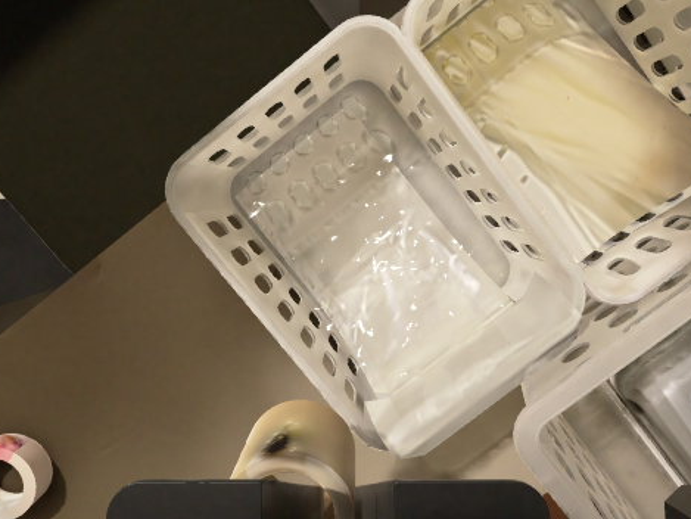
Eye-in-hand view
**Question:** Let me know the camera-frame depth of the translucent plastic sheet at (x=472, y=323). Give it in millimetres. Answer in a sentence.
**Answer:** The translucent plastic sheet at (x=472, y=323) sits 242 mm from the camera.

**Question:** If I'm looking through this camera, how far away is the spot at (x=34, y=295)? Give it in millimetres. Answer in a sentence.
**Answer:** The estimated depth of the spot at (x=34, y=295) from the camera is 610 mm.

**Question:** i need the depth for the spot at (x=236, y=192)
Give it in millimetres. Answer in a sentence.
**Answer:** The distance from the camera to the spot at (x=236, y=192) is 294 mm.

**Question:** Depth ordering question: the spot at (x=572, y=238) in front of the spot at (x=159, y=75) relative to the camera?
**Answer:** Yes.

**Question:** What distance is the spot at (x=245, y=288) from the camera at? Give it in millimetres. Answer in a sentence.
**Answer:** By my estimate, the spot at (x=245, y=288) is 223 mm from the camera.

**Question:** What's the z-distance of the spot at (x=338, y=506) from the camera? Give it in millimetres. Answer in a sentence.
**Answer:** The z-distance from the camera to the spot at (x=338, y=506) is 150 mm.

